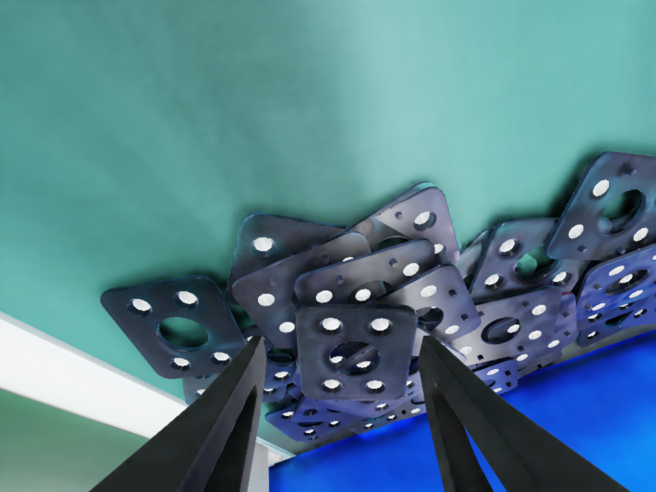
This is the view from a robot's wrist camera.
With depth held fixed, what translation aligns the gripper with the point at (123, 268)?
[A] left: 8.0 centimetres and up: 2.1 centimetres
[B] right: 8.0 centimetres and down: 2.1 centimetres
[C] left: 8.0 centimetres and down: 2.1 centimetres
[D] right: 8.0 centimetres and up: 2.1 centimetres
[A] left: 8.0 centimetres and up: 2.1 centimetres
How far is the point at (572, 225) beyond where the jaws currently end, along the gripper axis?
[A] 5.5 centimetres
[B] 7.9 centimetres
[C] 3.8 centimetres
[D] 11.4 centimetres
[C] 3.8 centimetres
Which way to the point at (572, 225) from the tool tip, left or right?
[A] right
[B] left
[A] right
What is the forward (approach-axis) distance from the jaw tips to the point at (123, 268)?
1.8 centimetres
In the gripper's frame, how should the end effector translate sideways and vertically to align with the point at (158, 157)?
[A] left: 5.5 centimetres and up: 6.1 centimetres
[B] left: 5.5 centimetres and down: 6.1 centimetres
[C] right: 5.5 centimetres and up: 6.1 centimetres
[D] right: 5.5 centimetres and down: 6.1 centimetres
[A] left: 5.5 centimetres and up: 6.1 centimetres
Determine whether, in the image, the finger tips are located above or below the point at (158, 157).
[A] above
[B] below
[B] below
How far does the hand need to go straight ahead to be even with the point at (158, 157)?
1.7 centimetres
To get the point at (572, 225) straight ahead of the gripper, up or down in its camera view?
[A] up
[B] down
[A] up
